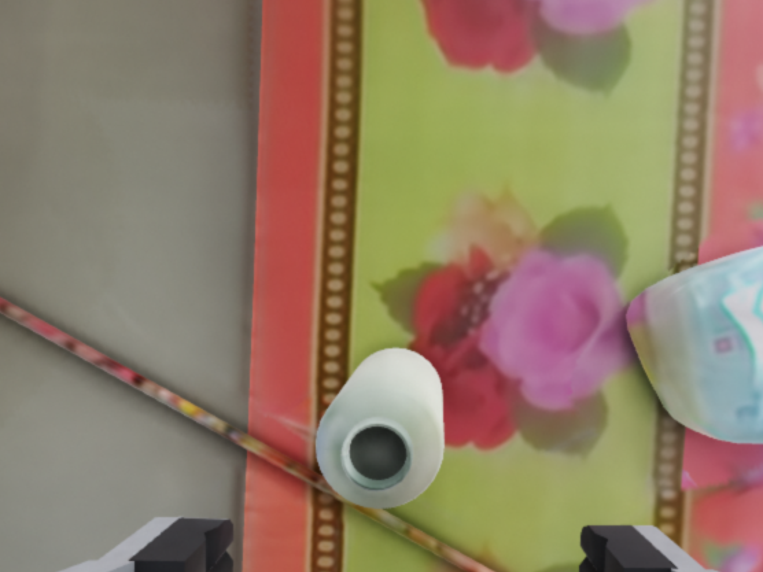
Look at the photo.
To aim the arm at the white thread cone, jog it 0.008 meters left and 0.023 meters up.
The surface at (560,0) lies to the gripper's right.
The surface at (125,332) lies ahead of the gripper tips, along the gripper axis, by 0.160 meters.
